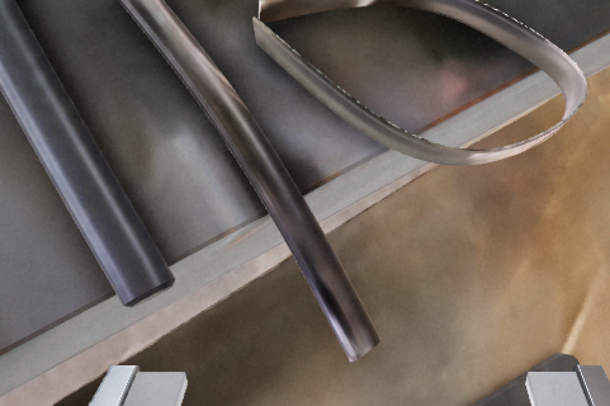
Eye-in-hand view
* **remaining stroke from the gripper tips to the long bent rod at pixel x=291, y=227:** 14.8 centimeters
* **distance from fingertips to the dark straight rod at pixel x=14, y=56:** 22.0 centimeters
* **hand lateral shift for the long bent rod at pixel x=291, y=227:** 3.1 centimeters left
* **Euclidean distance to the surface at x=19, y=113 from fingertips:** 21.0 centimeters
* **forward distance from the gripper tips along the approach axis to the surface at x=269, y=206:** 15.4 centimeters
